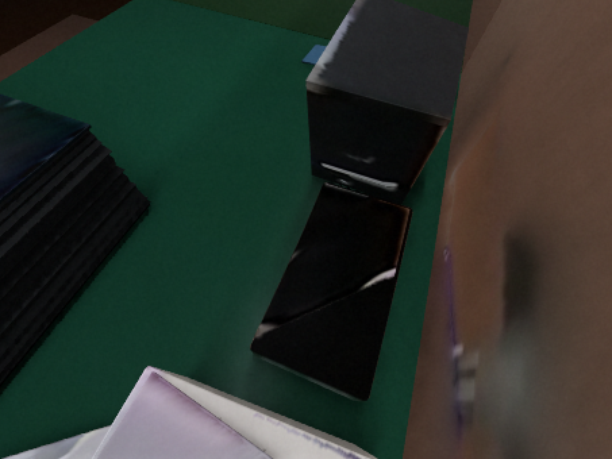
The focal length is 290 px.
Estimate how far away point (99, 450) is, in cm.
20.9
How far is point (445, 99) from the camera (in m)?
0.354
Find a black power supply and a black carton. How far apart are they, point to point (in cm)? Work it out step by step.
Black power supply: pixel (346, 290), depth ≈ 35.0 cm
Black carton: pixel (364, 120), depth ≈ 34.4 cm
Difference across the image ≈ 20.7 cm
Depth difference = 35.0 - 34.4 = 0.6 cm
Total distance = sqrt(difference across the image^2 + depth difference^2) = sqrt(20.7^2 + 0.6^2) = 20.7 cm
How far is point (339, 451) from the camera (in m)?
0.214
